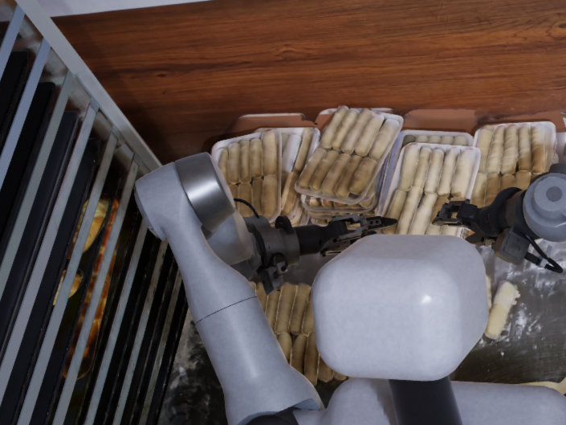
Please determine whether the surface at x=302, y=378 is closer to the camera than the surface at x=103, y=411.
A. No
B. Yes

B

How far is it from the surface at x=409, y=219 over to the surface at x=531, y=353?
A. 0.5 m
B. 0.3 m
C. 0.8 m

B

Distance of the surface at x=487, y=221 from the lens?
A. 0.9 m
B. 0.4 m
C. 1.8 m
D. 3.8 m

C

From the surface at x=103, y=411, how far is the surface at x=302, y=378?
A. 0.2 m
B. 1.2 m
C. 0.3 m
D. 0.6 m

D

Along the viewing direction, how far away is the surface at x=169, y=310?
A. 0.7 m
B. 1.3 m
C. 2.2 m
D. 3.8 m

C

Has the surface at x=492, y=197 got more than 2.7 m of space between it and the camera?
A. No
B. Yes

A

